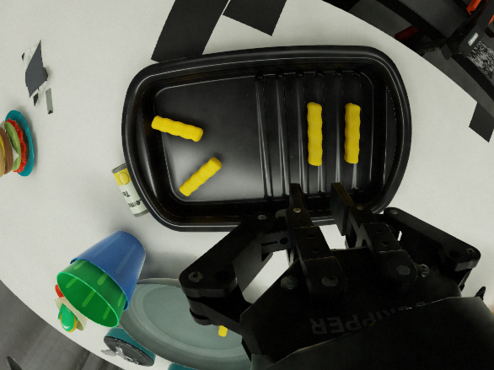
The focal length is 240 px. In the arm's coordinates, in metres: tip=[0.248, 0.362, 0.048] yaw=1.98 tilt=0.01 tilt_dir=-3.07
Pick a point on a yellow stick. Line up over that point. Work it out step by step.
Yellow stick: pixel (175, 126)
Spot straight below the gripper: (305, 171)
Error right in the picture ~ -0.114 m
Error up in the picture ~ 0.045 m
Picture right, in the arm's axes = (cos(yaw), sin(yaw)) = (cos(1.98), sin(1.98)) = (-0.398, 0.917)
Picture up, in the arm's axes = (-sin(yaw), cos(yaw)) = (-0.917, -0.398)
Move = error right * picture right + error up * picture up = -0.114 * (-0.398, 0.917) + 0.045 * (-0.917, -0.398) = (0.004, -0.122) m
Target = tip + move = (0.248, 0.362) + (0.004, -0.122) = (0.252, 0.240) m
Distance to move = sqrt(0.004**2 + (-0.122)**2) = 0.122 m
Lined up already (within 0.02 m)? 0.122 >= 0.02, so no
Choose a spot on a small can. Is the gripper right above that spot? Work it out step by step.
Small can: pixel (140, 206)
Spot straight below the gripper: (305, 171)
Error right in the picture ~ -0.159 m
Error up in the picture ~ -0.029 m
Picture right, in the arm's axes = (cos(yaw), sin(yaw)) = (cos(1.98), sin(1.98)) = (-0.398, 0.917)
Picture up, in the arm's axes = (-sin(yaw), cos(yaw)) = (-0.917, -0.398)
Move = error right * picture right + error up * picture up = -0.159 * (-0.398, 0.917) + (-0.029) * (-0.917, -0.398) = (0.090, -0.134) m
Target = tip + move = (0.248, 0.362) + (0.090, -0.134) = (0.338, 0.228) m
Distance to move = sqrt(0.090**2 + (-0.134)**2) = 0.161 m
Lined up (within 0.02 m)? 0.161 >= 0.02, so no
